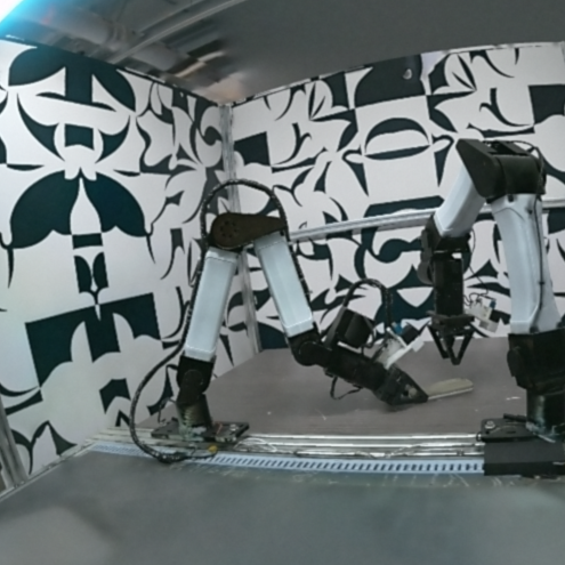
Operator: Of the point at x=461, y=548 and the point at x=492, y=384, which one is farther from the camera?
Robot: The point at x=492, y=384 is further away.
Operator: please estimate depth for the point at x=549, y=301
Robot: I'd say 20.6in.
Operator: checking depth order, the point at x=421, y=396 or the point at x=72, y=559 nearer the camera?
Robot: The point at x=72, y=559 is closer.
